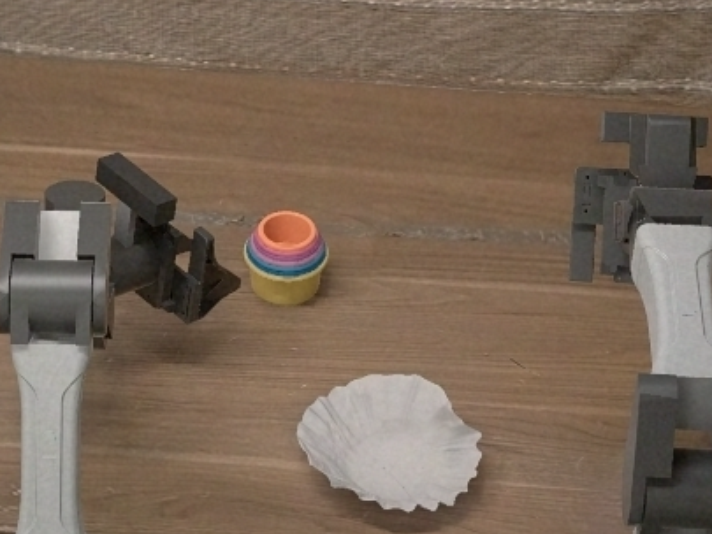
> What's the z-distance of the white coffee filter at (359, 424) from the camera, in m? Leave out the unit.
2.63
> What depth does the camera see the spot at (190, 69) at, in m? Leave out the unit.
3.09
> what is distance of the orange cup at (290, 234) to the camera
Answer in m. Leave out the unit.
2.78
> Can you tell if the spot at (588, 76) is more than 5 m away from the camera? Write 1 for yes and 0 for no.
0
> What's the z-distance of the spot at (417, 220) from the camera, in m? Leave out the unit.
2.89
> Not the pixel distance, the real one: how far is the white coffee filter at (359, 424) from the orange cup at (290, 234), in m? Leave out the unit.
0.25
